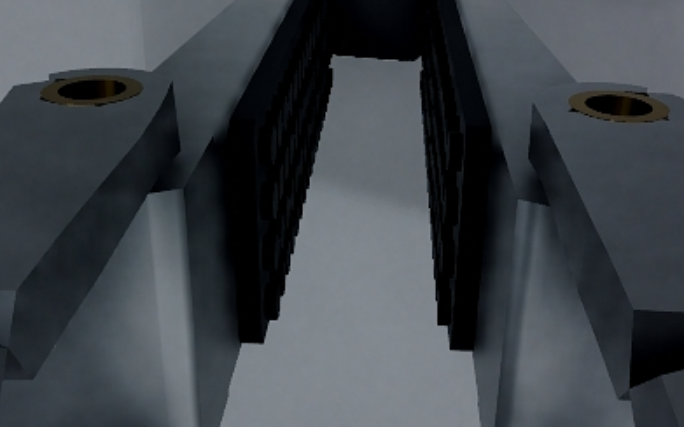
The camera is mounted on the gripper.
> What's the depth to the point at (x=504, y=4) in cm?
about 9.9 cm
> Depth order question: does the point at (x=488, y=259) come after the point at (x=457, y=6) going away from the camera? Return a boolean.
false
> What depth would a depth sensor at the camera report for the point at (x=217, y=72) in cm?
about 7.3 cm
> Check if the point at (x=317, y=119) is closer to camera than the point at (x=221, y=394). Return a boolean.
false
> Given 5.4 cm, is the point at (x=238, y=216) nearer the camera than that? Return a boolean.
false
